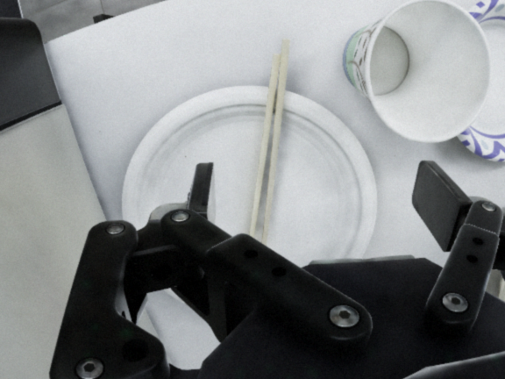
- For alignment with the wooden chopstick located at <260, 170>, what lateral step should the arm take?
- 13 mm to the left
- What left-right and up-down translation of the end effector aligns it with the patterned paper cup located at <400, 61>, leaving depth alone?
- 108 mm to the right, then 19 mm up
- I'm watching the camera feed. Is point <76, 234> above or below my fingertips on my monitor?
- below
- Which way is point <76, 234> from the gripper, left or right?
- left
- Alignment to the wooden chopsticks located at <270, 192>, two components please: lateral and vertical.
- 4 mm to the left, then 92 mm down
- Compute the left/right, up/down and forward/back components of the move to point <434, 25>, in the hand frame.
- 106 mm to the right, then 58 mm up, then 110 mm forward
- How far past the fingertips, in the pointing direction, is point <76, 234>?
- 92 mm
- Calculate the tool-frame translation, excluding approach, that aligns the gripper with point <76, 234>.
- 160 mm to the left, then 99 mm down
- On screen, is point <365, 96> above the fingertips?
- yes
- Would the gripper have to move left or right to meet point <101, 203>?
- left
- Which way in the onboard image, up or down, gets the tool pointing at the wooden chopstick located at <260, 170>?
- down
